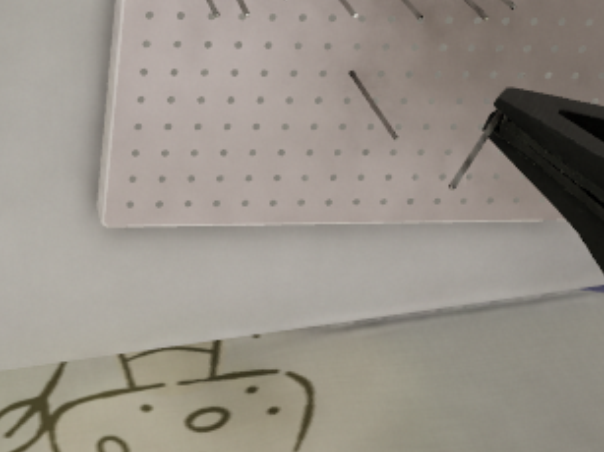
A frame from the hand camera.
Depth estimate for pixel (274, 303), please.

Approximately 19.4 in

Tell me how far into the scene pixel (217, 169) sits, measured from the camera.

Approximately 17.4 in

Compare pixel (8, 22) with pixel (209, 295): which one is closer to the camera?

Pixel (8, 22)

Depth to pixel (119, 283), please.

Approximately 18.5 in

